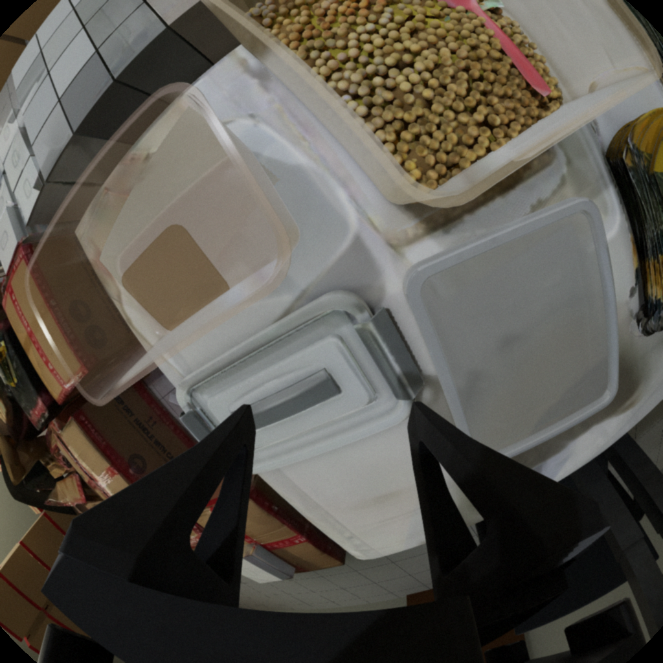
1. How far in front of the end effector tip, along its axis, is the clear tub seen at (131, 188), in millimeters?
Looks like 144 millimeters.
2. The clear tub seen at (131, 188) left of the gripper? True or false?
true
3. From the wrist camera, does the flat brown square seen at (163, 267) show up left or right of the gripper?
For the flat brown square seen at (163, 267), it's left.
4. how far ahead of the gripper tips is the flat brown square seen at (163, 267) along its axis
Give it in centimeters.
20.0 centimeters along the approach axis.
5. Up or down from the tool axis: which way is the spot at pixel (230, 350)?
In gripper coordinates, the vertical direction toward the spot at pixel (230, 350) is down.
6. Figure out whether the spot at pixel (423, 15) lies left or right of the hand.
Should be right.
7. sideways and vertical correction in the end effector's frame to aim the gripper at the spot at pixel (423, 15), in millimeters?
To center the spot at pixel (423, 15) on the tool axis, the gripper moves 71 millimeters to the right and 222 millimeters up.
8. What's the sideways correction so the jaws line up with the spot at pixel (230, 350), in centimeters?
9.9 centimeters to the left.
